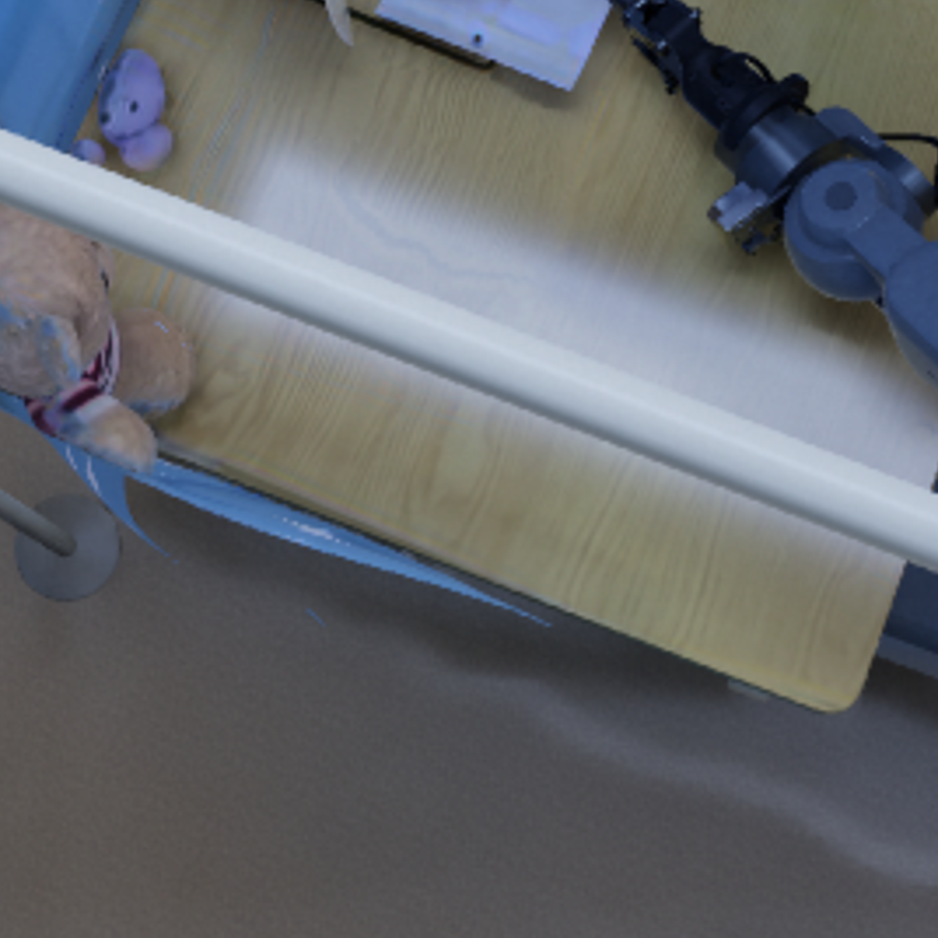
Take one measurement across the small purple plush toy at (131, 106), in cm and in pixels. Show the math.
Real span: about 8.8 cm
Endpoints: (124, 53), (140, 170)
Span in the image = sqrt((140 - 124)^2 + (170 - 53)^2) = 118 px
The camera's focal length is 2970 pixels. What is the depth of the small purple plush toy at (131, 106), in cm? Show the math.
Distance from the camera = focal length * real span / span in the image = 2970 * 8.8 / 118 = 221.5 cm
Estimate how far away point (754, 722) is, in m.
2.774
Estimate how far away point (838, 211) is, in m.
2.001
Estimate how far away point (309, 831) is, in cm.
277.5
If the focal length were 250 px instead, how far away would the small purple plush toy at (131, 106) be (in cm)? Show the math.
Distance from the camera = focal length * real span / span in the image = 250 * 8.8 / 118 = 18.6 cm
